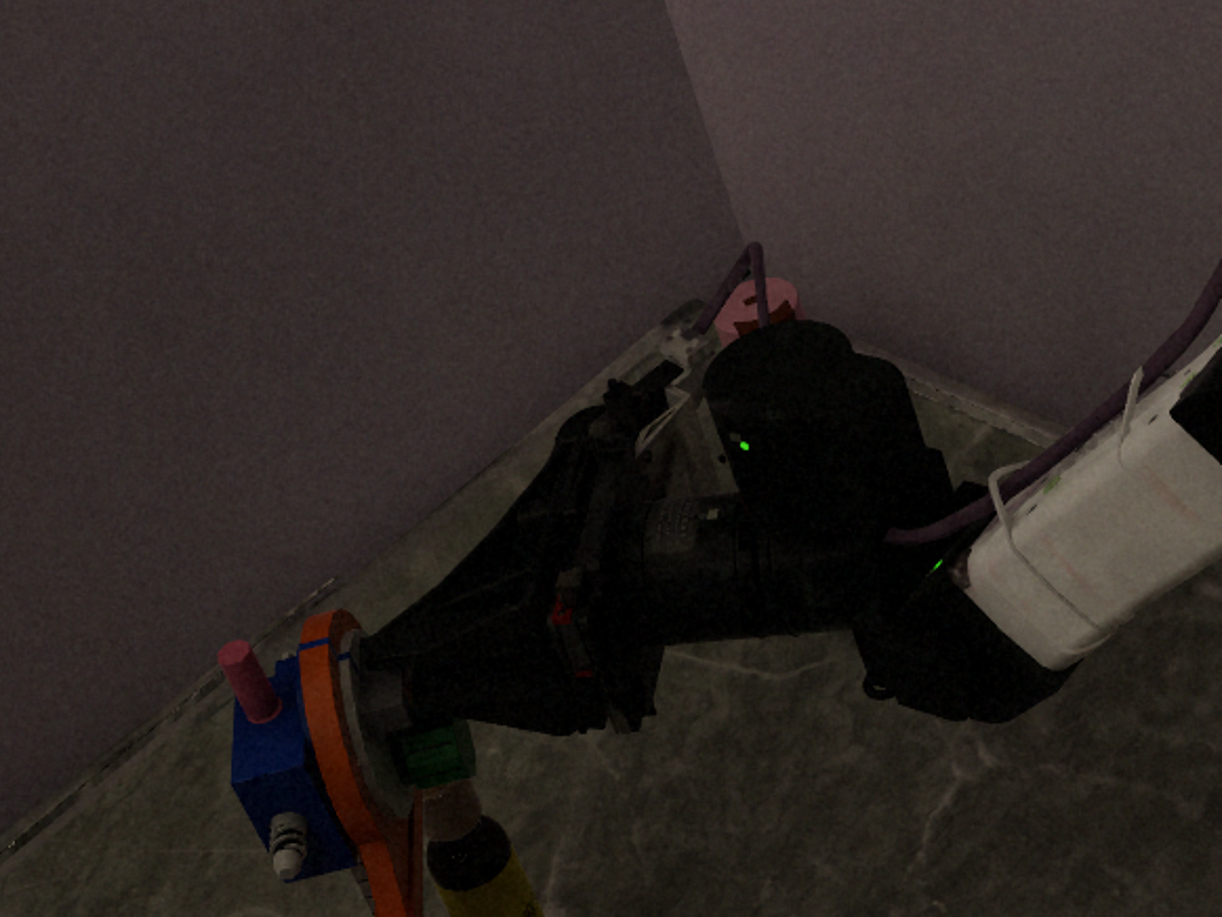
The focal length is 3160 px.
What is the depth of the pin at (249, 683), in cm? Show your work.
Physical size ≈ 3.4 cm
Opposite edges: (229, 642), (267, 718)
Size in the image = √((267 - 229)² + (718 - 642)²) = 85 px
Distance = focal length · physical size / size in the image = 3160 · 3.4 / 85 = 126.4 cm
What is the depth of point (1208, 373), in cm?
95.2
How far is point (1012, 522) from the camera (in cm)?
110.1
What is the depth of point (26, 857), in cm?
166.2
